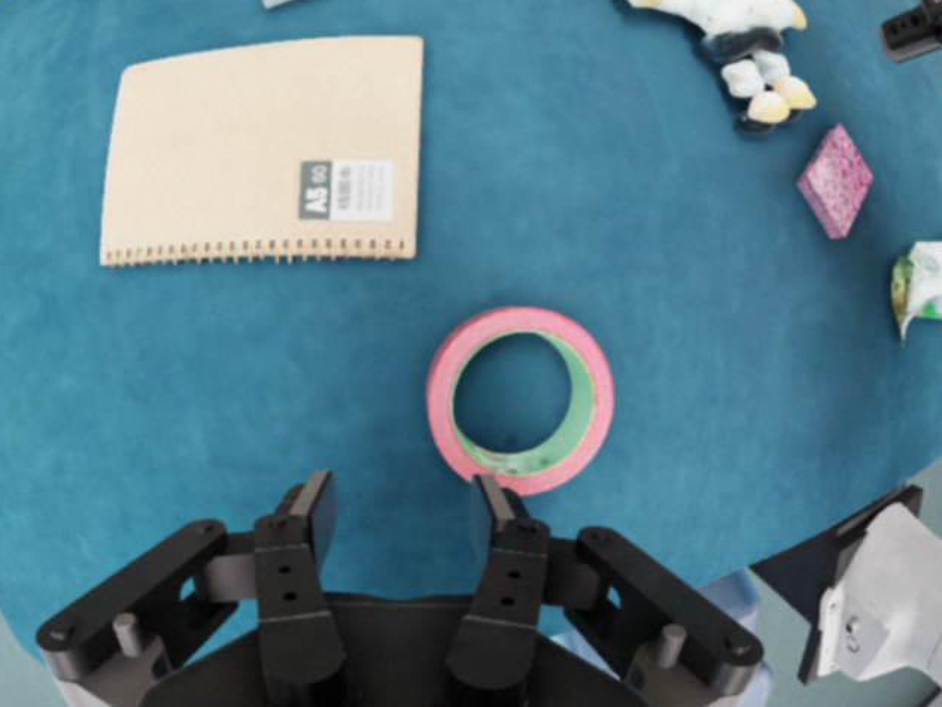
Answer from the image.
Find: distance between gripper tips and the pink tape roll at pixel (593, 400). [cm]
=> approx. 13.9 centimetres
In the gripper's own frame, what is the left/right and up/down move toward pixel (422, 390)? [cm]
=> right: 1.0 centimetres and up: 1.4 centimetres
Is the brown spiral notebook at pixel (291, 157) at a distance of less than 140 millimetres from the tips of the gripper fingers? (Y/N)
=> N
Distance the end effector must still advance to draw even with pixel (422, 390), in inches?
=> approx. 5.1 inches
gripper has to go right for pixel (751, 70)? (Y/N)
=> Y
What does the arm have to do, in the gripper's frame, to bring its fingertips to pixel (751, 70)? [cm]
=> right: 23.4 centimetres, up: 24.5 centimetres and forward: 9.8 centimetres
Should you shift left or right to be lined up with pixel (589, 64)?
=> right
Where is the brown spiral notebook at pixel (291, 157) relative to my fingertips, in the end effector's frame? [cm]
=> left: 6.8 centimetres, up: 15.6 centimetres and forward: 12.6 centimetres
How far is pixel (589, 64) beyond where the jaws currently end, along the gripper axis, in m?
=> approx. 0.132 metres
